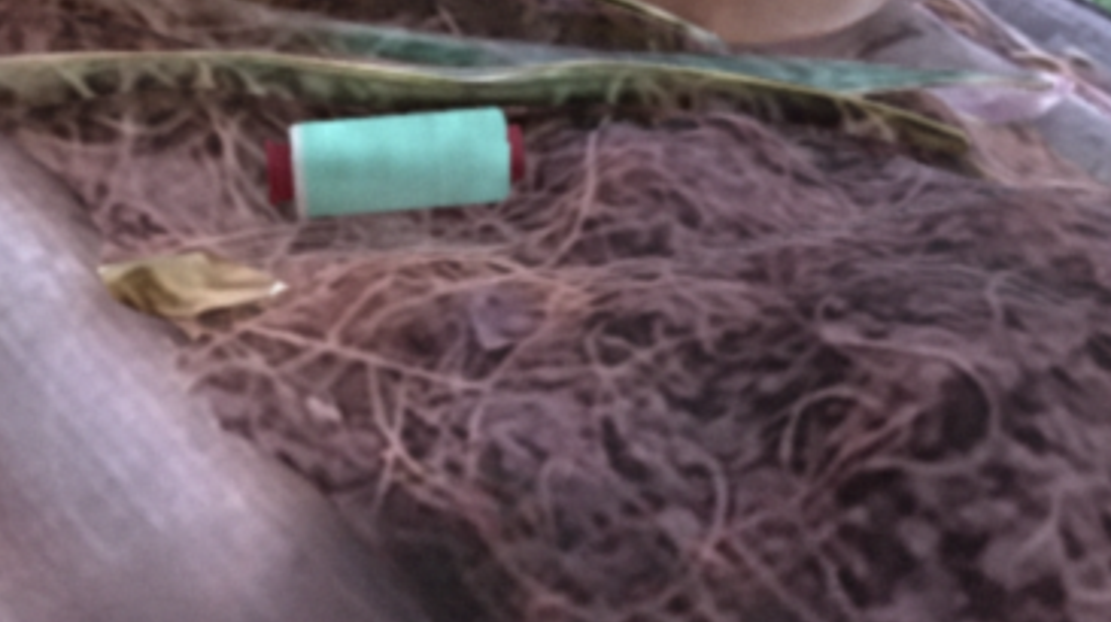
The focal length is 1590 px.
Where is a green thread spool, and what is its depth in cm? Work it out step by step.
Pixel: (371, 165)
Edges: (267, 173), (524, 152)
Size in the image = sqrt((524 - 267)**2 + (173 - 152)**2) = 258 px
Real size ~ 5.4 cm
Depth = focal length * real size / size in the image = 1590 * 5.4 / 258 = 33.3 cm
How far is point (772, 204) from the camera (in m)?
0.328
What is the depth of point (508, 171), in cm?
33.3
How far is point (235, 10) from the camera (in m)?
0.383
